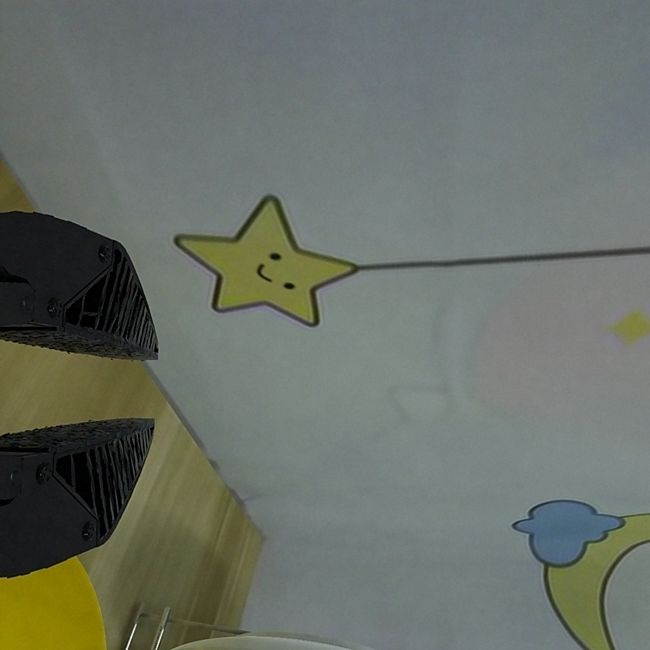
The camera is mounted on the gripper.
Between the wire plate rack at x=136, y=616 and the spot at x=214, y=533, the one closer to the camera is the wire plate rack at x=136, y=616.
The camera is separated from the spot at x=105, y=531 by fifteen centimetres.
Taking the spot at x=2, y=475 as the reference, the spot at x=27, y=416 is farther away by seventeen centimetres.
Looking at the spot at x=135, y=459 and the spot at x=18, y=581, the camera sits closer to the spot at x=135, y=459.
